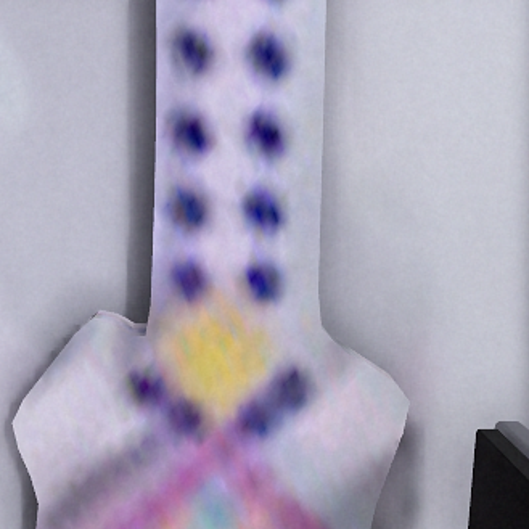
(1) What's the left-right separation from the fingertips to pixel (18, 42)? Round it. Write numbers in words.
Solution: Three centimetres to the left
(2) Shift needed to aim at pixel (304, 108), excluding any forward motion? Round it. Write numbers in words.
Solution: One centimetre to the right; six centimetres up
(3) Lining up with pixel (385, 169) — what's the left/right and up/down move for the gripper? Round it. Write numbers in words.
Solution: Three centimetres to the right; five centimetres up
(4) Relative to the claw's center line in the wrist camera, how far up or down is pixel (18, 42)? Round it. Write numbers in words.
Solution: Seven centimetres up
